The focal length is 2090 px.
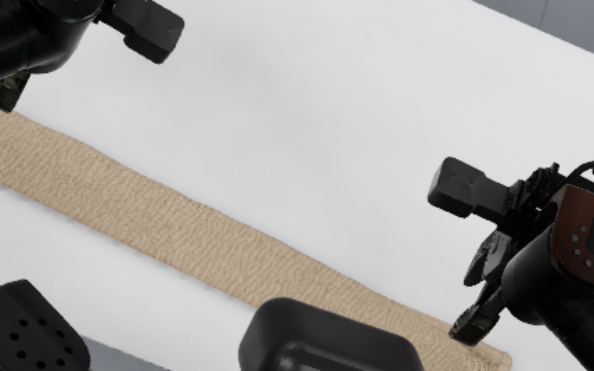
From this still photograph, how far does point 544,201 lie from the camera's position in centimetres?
207.4

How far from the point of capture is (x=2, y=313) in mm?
1681

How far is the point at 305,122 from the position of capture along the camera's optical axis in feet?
8.187

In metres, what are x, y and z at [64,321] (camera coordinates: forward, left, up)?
(1.713, 0.191, -0.112)

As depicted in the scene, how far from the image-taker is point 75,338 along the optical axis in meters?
1.703

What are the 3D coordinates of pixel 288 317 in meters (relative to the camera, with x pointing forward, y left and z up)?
(1.678, 0.007, -0.106)

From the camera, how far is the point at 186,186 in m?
2.415

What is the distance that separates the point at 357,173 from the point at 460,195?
39.1cm

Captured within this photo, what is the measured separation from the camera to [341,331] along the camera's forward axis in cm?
169.4

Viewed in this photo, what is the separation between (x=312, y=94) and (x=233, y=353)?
1.131 ft

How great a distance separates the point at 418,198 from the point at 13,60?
0.730 m

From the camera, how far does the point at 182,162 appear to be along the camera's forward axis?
7.949 ft

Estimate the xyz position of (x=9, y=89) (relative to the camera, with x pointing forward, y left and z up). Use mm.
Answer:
(2121, 293, 98)

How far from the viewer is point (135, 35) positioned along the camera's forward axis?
2060 millimetres

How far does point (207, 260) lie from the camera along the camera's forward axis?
2.375 metres

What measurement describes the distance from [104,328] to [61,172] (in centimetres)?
18.3

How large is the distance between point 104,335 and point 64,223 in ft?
0.447
